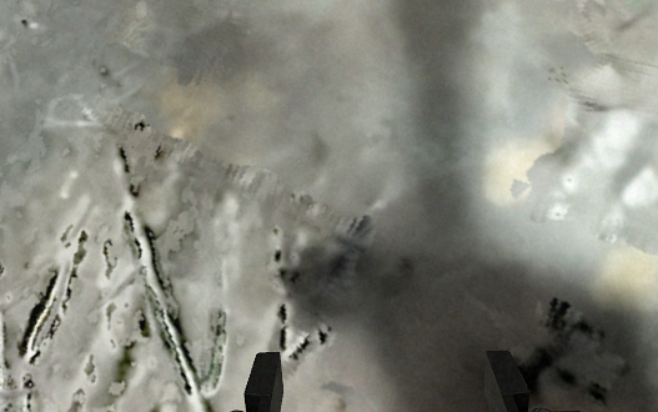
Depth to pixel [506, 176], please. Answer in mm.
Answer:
258
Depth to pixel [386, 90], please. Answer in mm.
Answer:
280
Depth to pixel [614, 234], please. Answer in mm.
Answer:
242
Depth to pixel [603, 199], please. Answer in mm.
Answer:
247
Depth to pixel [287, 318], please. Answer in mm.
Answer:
258
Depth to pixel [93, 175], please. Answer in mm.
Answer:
297
